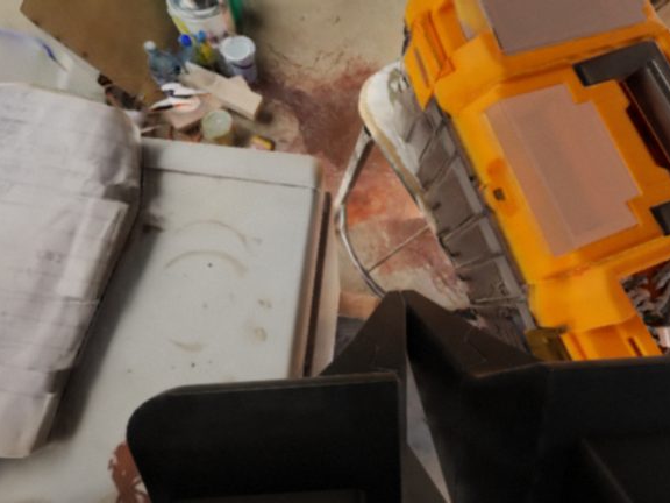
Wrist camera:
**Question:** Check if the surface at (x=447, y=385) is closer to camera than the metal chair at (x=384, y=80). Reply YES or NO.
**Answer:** YES

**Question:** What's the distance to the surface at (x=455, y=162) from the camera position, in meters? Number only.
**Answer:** 0.305

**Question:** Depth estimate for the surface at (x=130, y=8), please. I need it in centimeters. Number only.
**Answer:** 109.6

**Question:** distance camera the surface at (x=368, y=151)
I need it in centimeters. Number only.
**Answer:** 54.7

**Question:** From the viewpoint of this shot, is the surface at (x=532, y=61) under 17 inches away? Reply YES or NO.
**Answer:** YES

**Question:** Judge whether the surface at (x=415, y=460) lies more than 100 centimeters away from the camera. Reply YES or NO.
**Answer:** NO

